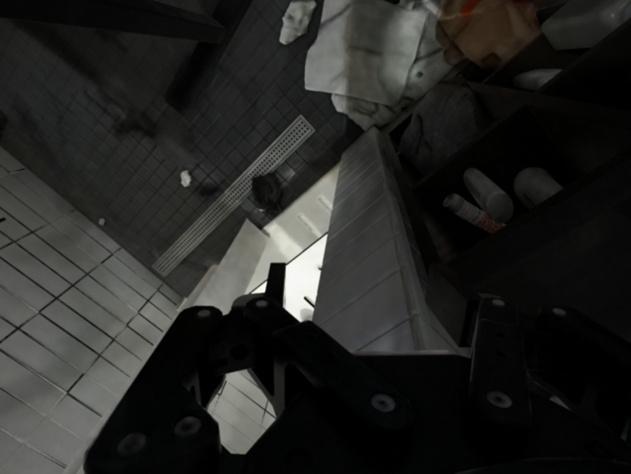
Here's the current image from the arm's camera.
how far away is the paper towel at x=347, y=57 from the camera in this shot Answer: 1.002 meters
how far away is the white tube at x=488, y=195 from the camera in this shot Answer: 0.435 meters
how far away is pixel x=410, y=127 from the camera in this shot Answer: 0.721 meters
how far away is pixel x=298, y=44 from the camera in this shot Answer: 1.057 meters
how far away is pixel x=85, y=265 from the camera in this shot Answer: 1.290 meters
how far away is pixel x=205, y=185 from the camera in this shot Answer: 1.293 meters
